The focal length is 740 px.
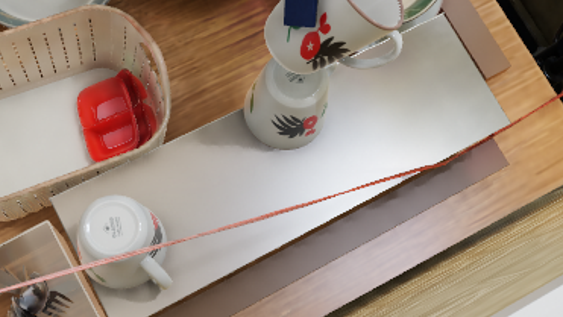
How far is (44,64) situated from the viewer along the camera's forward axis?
0.79m

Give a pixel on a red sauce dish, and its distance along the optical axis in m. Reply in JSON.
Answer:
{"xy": [96, 117], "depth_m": 0.813}

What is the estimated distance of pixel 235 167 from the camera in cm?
73.0

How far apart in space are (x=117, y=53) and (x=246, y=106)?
17.5 centimetres

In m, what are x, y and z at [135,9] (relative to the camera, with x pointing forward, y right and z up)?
(0.860, -0.167, 0.170)

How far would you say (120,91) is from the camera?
807 millimetres

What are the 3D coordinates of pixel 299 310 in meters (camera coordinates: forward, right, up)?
(0.788, 0.019, -0.162)

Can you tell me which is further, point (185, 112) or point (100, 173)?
point (185, 112)

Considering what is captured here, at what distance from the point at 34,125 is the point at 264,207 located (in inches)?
10.94

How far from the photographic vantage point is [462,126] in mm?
770

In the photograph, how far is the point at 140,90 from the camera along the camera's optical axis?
778mm

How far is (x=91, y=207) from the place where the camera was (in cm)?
61.1

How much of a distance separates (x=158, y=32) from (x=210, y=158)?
0.20m

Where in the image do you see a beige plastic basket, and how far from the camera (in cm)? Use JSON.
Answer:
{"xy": [12, 156], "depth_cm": 79.1}

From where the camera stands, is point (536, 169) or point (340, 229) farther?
point (536, 169)

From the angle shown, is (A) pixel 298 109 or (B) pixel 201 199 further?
(B) pixel 201 199

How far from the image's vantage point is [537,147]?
0.88 m

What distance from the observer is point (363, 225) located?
814 millimetres

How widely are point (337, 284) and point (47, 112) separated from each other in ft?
1.20
